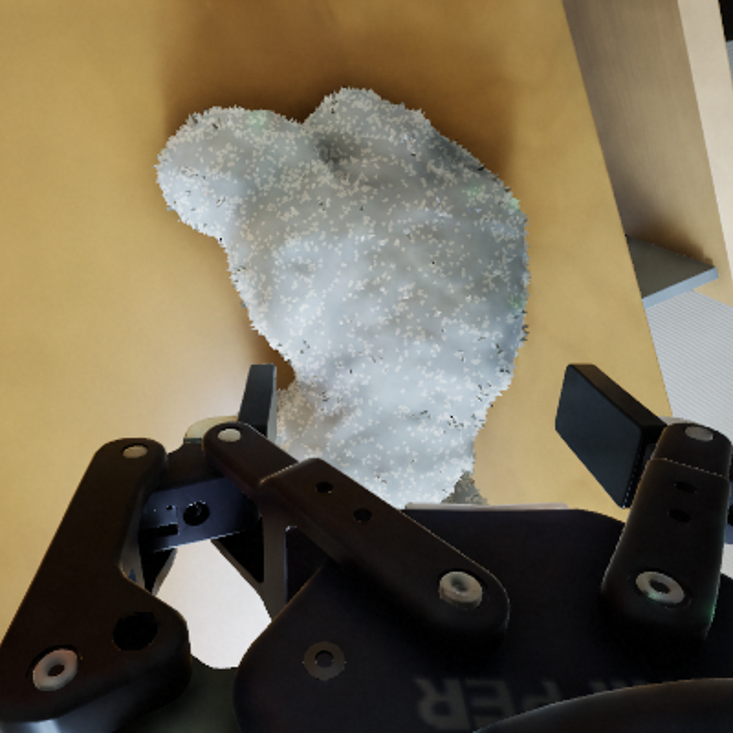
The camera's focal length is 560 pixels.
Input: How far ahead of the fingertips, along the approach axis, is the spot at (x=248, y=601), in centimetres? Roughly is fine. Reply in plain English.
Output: Estimated 5 centimeters.
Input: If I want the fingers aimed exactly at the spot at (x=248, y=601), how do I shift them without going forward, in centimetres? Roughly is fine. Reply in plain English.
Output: 6 centimeters left and 15 centimeters down, then it's aligned.
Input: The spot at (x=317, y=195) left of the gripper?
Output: yes
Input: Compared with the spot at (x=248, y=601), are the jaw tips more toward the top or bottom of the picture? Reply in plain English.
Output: The jaw tips are nearer the top of the picture than the spot at (x=248, y=601).
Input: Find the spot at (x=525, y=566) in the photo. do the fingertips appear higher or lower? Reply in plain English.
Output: In the photo, the fingertips appear higher than the spot at (x=525, y=566).
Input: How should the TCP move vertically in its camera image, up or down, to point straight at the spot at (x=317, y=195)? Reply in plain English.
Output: Should be up.
